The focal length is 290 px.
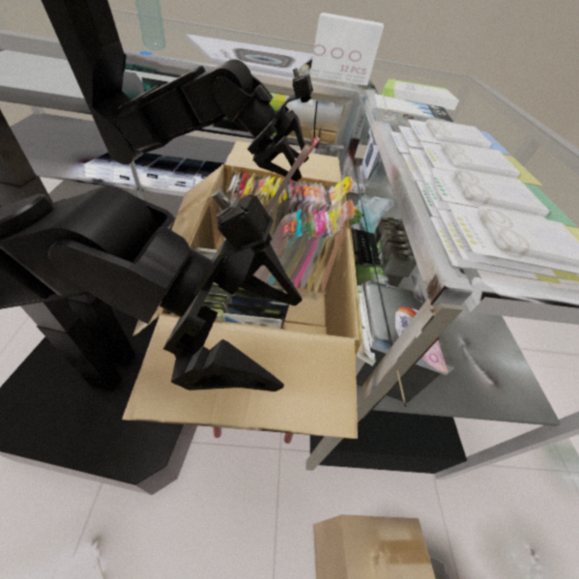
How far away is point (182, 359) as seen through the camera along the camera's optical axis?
0.792 feet

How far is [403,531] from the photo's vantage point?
0.71m

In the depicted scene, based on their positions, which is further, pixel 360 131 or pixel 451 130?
pixel 360 131

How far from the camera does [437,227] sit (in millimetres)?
432

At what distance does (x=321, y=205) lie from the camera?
0.72m

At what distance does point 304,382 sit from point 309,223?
0.40 metres

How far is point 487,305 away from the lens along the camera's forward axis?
1.189 feet

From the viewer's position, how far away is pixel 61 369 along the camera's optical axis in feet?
3.26

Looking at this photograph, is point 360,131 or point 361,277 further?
point 360,131

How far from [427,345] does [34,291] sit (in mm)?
469

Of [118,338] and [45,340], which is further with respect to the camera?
[45,340]

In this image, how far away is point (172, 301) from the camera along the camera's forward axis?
23.1 cm

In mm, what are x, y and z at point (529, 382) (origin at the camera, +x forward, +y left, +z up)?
(768, -630, -246)

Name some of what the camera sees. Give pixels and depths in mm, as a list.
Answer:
- flat white packages [486,228]: 402 mm
- cardboard box [390,564]: 664 mm
- white box [334,57]: 846 mm
- translucent green bottle [153,16]: 796 mm

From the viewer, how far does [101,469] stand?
0.82 meters

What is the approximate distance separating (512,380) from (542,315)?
1.697ft

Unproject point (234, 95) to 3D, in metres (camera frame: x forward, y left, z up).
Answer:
(0.480, 0.088, 0.308)

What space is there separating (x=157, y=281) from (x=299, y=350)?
10.87 inches
